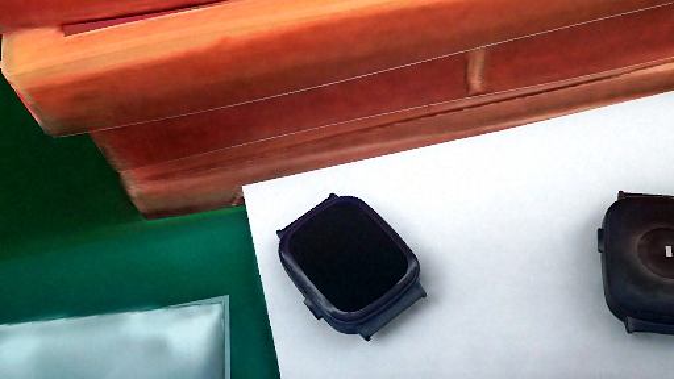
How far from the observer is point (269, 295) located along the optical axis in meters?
0.288

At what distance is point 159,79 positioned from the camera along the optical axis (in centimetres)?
24.8

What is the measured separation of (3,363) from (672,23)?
28.9 cm

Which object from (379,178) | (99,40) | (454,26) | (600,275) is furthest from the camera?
(379,178)

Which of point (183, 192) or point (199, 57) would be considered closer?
point (199, 57)

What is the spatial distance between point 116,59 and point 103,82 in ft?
0.034

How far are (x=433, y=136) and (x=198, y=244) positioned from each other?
109 millimetres

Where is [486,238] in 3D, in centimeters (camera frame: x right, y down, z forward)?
(5.8, 1.9, 29.2)

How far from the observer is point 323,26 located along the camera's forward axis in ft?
0.798

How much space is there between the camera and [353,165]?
31.7cm

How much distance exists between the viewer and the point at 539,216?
0.295m

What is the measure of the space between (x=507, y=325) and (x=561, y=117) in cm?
9.9

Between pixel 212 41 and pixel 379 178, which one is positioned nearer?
pixel 212 41

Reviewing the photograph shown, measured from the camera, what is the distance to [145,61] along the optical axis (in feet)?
0.788

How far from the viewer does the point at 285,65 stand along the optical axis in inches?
10.01

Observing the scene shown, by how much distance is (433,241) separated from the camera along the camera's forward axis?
29.4cm

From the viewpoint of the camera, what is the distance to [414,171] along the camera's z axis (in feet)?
1.025

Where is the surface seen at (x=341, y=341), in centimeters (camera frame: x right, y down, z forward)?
(0.2, 5.6, 27.5)

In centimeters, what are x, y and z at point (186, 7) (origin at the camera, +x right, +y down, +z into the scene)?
(-4.9, -5.9, 24.1)

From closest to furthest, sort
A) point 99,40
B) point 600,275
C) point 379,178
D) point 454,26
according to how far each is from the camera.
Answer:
point 99,40 < point 454,26 < point 600,275 < point 379,178

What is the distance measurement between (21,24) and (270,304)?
132mm

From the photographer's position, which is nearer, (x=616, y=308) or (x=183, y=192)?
(x=616, y=308)

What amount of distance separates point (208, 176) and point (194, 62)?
3.01 inches
